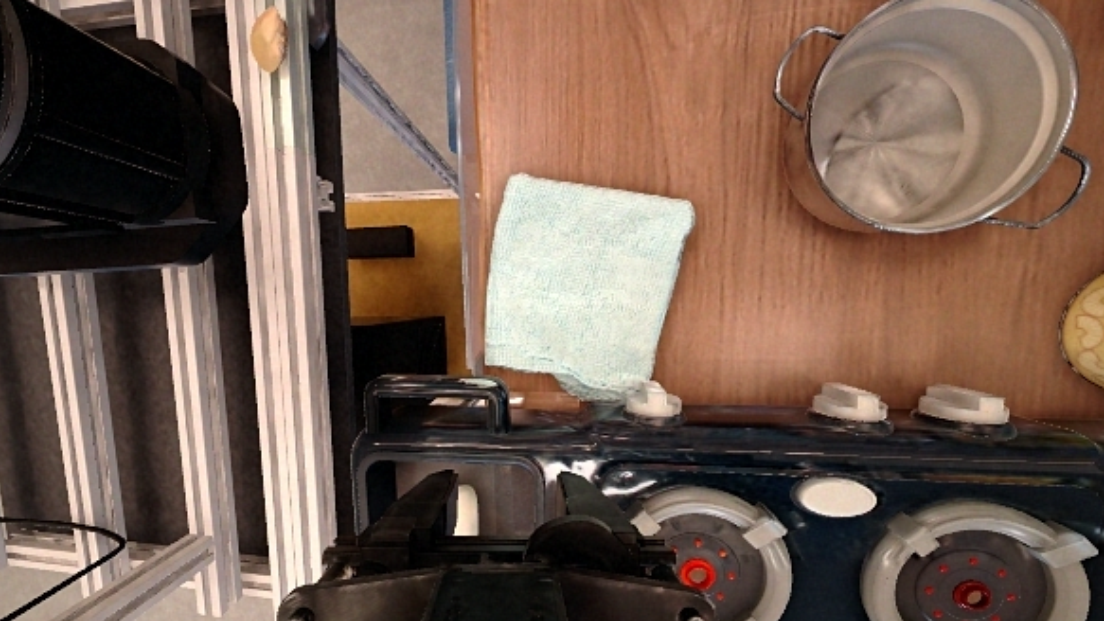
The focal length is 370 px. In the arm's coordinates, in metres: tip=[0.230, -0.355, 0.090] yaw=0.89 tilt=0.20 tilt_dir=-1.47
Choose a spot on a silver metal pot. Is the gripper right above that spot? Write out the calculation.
Silver metal pot: pixel (917, 89)
Going straight down, the gripper lands at: (517, 463)
Gap right in the picture ≈ 0.192 m
Gap up in the picture ≈ 0.184 m
Picture right, in the arm's axes = (cos(yaw), sin(yaw)) = (cos(0.89), sin(0.89)) = (0.629, 0.777)
Picture up, in the arm's axes = (-sin(yaw), cos(yaw)) = (-0.777, 0.629)
Move = gap right * picture right + gap up * picture up = 0.192 * (0.629, 0.777) + 0.184 * (-0.777, 0.629) = (-0.022, 0.265) m
Target = tip + move = (0.230, -0.355) + (-0.022, 0.265) = (0.208, -0.090) m
Distance to move = sqrt((-0.022)^2 + 0.265^2) = 0.266 m
Lined up (within 0.02 m)? 0.266 >= 0.02, so no
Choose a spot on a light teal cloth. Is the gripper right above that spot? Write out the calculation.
Light teal cloth: pixel (603, 334)
Going straight down, the gripper lands at: (517, 463)
Gap right in the picture ≈ 0.044 m
Gap up in the picture ≈ 0.063 m
Picture right, in the arm's axes = (cos(yaw), sin(yaw)) = (cos(0.89), sin(0.89)) = (0.629, 0.777)
Picture up, in the arm's axes = (-sin(yaw), cos(yaw)) = (-0.777, 0.629)
Move = gap right * picture right + gap up * picture up = 0.044 * (0.629, 0.777) + 0.063 * (-0.777, 0.629) = (-0.021, 0.074) m
Target = tip + move = (0.230, -0.355) + (-0.021, 0.074) = (0.209, -0.281) m
Distance to move = sqrt((-0.021)^2 + 0.074^2) = 0.077 m
Lined up (within 0.02 m)? 0.077 >= 0.02, so no
